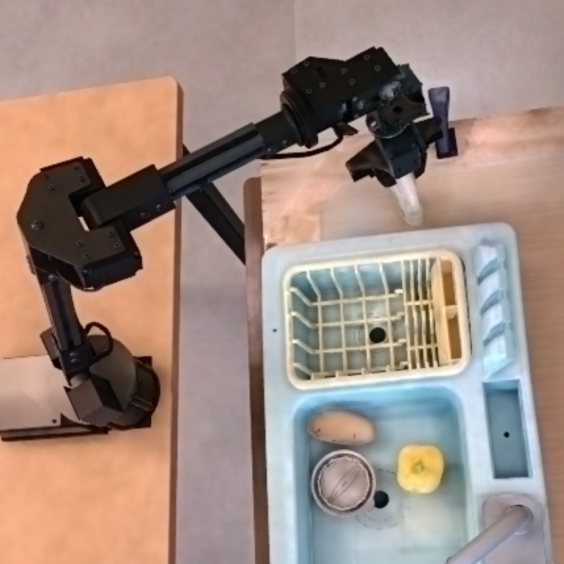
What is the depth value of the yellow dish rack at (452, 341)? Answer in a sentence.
The camera sees the yellow dish rack at (452, 341) at a depth of 810mm.
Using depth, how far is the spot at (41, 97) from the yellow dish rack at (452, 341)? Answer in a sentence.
The distance from the spot at (41, 97) to the yellow dish rack at (452, 341) is 662mm.
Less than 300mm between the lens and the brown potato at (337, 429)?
no
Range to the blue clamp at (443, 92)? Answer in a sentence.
In this image, the depth of the blue clamp at (443, 92) is roughly 911mm.
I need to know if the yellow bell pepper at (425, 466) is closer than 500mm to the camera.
no
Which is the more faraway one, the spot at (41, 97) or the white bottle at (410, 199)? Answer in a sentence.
Between the spot at (41, 97) and the white bottle at (410, 199), the object deeper in the scene is the spot at (41, 97).
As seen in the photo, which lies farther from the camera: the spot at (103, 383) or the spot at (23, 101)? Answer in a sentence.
In terms of distance to the camera, between the spot at (103, 383) and the spot at (23, 101) the larger belongs to the spot at (23, 101).
